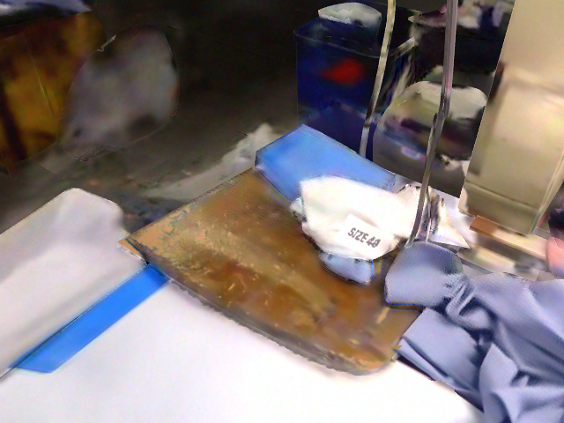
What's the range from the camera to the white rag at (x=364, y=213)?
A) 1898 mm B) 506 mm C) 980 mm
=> C
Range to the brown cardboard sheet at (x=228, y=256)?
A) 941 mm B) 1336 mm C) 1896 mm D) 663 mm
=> A
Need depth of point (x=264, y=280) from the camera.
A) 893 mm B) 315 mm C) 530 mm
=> A
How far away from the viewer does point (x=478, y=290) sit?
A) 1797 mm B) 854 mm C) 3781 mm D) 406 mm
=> B
